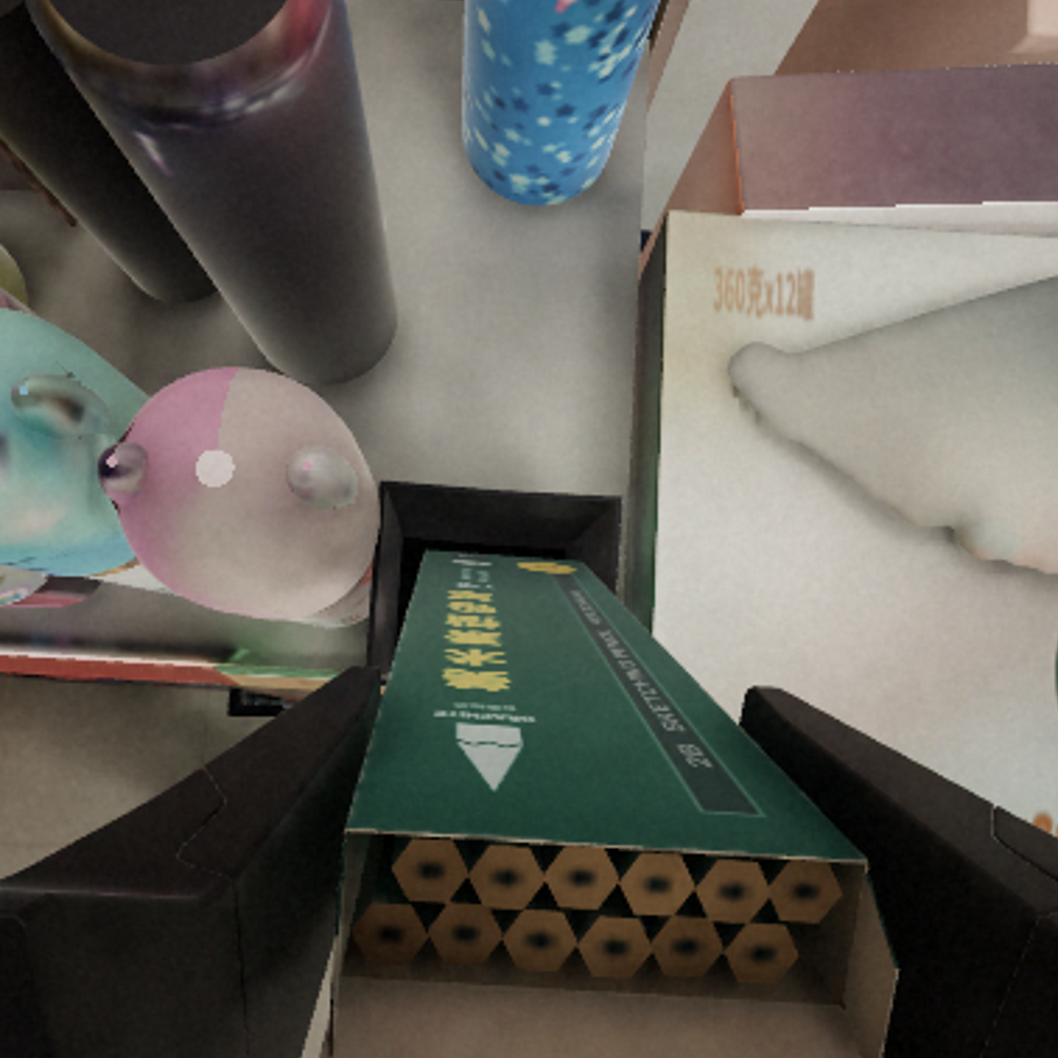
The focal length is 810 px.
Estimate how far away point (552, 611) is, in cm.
17.4
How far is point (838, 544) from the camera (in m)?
0.291
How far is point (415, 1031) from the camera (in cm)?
6.9
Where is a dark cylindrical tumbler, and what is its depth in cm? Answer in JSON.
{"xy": [295, 244], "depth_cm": 22.1}
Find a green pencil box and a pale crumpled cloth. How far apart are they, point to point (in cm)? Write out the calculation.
Green pencil box: at (673, 983), depth ~ 7.9 cm
Pale crumpled cloth: at (939, 398), depth ~ 27.4 cm
Offset in the image plane ~ 17.2 cm
Depth offset = 27.4 - 7.9 = 19.5 cm
Total distance = sqrt(offset in the image plane**2 + depth offset**2) = sqrt(17.2**2 + 19.5**2) = 26.0 cm
